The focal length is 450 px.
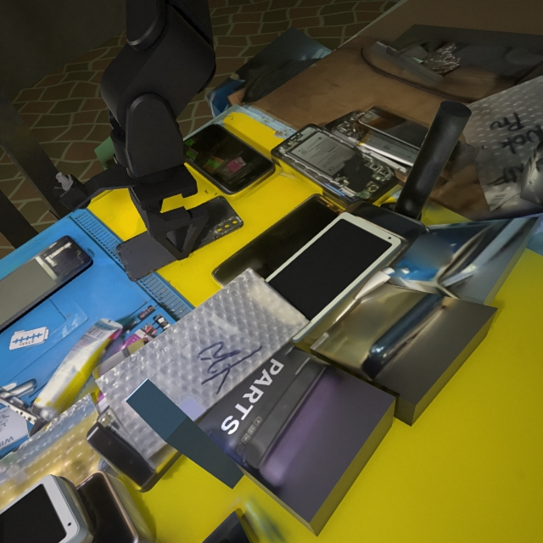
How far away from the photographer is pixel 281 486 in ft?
1.066

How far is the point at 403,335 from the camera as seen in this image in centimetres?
39.6

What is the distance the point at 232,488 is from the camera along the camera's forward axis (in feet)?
1.280

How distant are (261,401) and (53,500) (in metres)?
0.173

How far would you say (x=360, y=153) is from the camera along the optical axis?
1.956 feet

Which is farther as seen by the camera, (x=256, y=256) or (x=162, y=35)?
(x=256, y=256)

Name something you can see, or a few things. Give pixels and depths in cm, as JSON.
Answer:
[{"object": "black phone", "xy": [205, 150], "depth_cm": 67.3}, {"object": "dark box", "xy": [315, 445], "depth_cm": 33.8}]

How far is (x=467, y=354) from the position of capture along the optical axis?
408mm

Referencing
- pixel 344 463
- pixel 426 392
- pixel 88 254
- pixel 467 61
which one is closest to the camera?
pixel 344 463

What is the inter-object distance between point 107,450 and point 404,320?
0.909 ft

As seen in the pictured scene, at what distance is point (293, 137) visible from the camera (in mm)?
648

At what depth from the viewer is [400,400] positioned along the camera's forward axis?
14.52 inches

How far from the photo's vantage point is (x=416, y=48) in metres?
0.754

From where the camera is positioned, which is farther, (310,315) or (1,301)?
(1,301)

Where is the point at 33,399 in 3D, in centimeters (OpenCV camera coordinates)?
(-25.1, 13.5, 47.5)

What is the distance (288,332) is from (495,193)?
0.327m

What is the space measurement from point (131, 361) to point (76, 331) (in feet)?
0.471

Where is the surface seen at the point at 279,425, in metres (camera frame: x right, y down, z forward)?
(0.006, 0.121, 0.353)
